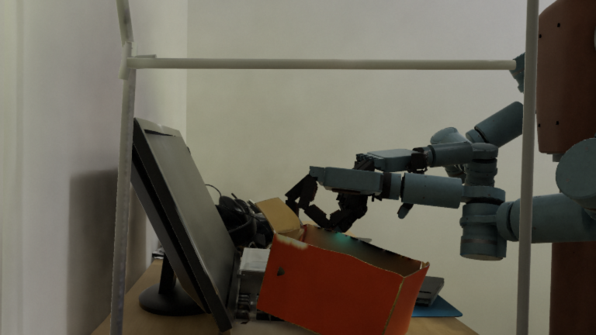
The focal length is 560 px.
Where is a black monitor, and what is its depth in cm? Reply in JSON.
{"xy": [213, 266], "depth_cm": 76.9}
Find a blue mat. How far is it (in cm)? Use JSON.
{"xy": [438, 306], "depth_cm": 88.3}
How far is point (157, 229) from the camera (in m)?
0.72
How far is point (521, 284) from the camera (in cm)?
57.2
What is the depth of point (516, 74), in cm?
144.2
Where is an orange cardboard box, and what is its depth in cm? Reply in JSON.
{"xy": [324, 299], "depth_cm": 68.7}
